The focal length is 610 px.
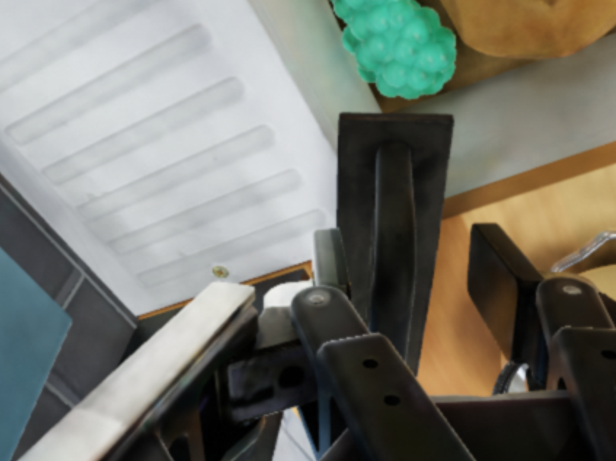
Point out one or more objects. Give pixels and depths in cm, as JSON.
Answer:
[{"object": "green toy", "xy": [377, 13], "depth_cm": 23.7}]

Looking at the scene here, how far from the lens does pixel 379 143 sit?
18.5cm

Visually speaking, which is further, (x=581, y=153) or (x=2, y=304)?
(x=581, y=153)

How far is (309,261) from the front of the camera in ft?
0.751

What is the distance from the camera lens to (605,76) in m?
0.224

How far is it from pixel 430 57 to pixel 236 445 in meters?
0.175

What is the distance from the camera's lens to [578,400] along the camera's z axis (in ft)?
0.290

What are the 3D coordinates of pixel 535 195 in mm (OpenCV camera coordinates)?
(74, -11, 196)

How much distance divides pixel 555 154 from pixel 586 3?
4.8 cm

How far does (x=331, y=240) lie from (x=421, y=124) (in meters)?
0.050

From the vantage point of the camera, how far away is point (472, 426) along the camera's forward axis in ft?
0.296

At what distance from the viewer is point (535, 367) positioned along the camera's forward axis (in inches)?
5.13

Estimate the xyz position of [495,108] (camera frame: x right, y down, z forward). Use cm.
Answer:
(7.7, -5.0, 24.6)

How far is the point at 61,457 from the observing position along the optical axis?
78mm

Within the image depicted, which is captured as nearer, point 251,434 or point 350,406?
point 350,406

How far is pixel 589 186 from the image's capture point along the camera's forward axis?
191 mm

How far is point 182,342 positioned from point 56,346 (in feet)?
0.305

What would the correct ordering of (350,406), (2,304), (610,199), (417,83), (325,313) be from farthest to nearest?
1. (417,83)
2. (610,199)
3. (2,304)
4. (325,313)
5. (350,406)
